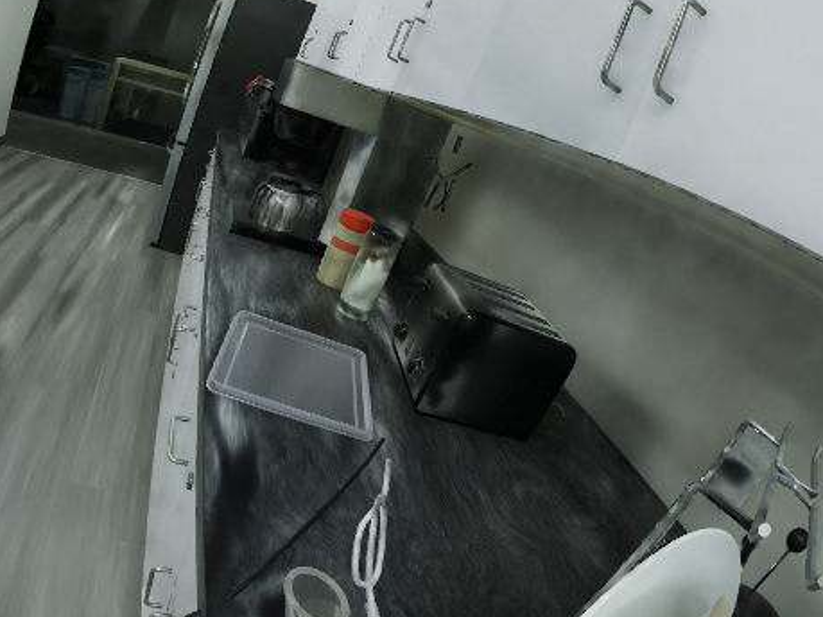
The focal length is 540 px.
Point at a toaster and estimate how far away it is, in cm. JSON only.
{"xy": [504, 381], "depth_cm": 81.8}
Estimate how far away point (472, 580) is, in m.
0.542
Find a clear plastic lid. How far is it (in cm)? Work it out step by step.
Location: (244, 370)
Endpoints: (220, 348), (369, 398)
Size in the image = sqrt((369 - 220)^2 + (398 - 348)^2) = 157 px
Actual size ≈ 23.6 cm
Depth = focal length * actual size / size in the image = 540 * 23.6 / 157 = 81.2 cm
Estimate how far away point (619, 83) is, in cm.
48.1
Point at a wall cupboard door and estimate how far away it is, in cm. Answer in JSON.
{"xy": [538, 72], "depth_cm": 62.8}
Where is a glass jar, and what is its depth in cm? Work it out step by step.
Location: (384, 237)
Endpoints: (350, 317), (389, 226)
Size in the image = sqrt((389 - 350)^2 + (317 - 226)^2) = 99 px
Actual size ≈ 19.8 cm
Depth = focal length * actual size / size in the image = 540 * 19.8 / 99 = 108.0 cm
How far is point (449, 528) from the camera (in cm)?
61.3
